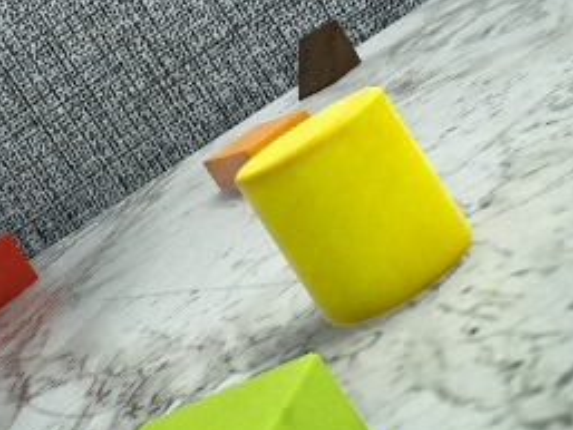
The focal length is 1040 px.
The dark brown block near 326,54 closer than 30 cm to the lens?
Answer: Nope.
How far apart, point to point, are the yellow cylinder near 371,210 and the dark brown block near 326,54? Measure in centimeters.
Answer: Roughly 38.9 cm.
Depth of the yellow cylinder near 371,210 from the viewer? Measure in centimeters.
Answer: Roughly 16.7 cm.
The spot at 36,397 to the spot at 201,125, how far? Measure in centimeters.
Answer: Roughly 48.9 cm.
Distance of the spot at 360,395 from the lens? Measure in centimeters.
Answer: Roughly 14.9 cm.
